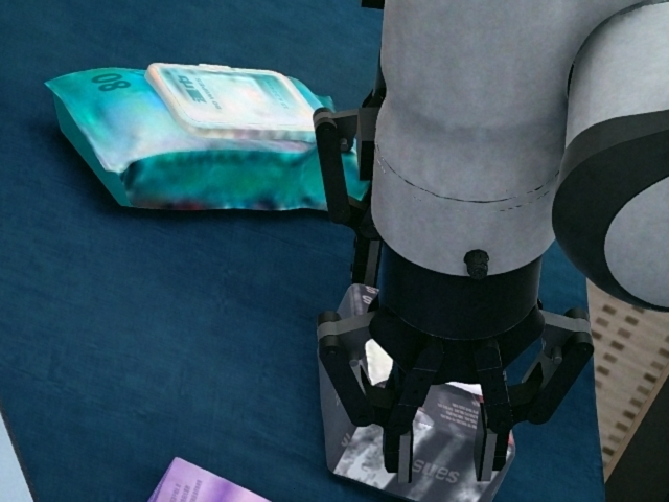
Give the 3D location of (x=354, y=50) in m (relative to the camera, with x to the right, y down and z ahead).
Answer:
(0.014, -0.133, 1.918)

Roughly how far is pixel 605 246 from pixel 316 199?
1.780 feet

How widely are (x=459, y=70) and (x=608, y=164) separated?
0.309 feet

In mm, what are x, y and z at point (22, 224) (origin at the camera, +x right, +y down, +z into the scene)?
(-170, -15, 1569)

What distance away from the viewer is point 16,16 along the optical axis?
69.39 inches

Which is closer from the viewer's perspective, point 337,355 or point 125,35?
point 337,355

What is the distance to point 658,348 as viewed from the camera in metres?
2.578

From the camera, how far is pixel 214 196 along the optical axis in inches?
64.93

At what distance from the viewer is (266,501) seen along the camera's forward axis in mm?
1385

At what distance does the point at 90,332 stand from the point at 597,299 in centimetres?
112.0

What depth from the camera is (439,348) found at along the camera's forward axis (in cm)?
136.8

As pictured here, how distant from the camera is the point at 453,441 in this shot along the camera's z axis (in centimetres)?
147.6

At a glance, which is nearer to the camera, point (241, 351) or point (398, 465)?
point (398, 465)

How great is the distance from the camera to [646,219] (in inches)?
45.68

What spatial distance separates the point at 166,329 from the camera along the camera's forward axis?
1.541 metres

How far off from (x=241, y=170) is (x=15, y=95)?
14.3cm
